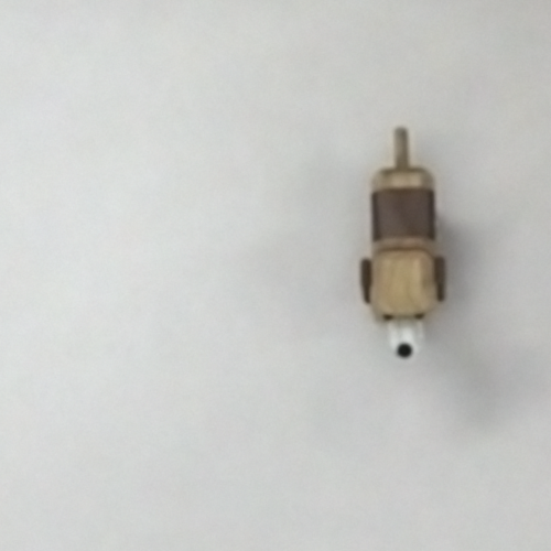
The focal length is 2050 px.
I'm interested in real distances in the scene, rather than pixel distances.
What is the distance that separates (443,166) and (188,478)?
0.13 metres

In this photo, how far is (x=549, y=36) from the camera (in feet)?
2.26

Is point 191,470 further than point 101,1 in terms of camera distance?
No

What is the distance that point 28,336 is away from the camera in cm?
66.7

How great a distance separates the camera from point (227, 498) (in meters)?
0.64

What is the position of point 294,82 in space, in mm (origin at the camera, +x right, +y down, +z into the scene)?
(6, -65, 691)

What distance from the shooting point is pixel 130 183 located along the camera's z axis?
2.242ft

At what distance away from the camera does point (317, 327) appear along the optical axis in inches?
25.95

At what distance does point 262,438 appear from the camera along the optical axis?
2.124ft

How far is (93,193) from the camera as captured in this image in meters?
0.68

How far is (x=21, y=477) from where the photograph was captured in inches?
25.59

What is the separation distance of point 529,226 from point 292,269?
78 mm

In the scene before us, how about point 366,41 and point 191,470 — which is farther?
point 366,41

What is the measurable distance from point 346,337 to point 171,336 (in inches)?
2.24

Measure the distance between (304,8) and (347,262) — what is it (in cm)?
9.4

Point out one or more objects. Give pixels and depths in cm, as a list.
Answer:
- puppy [399, 269]: 61.2 cm

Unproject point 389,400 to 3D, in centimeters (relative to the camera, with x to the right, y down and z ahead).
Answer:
(3.6, 4.0, 64.8)
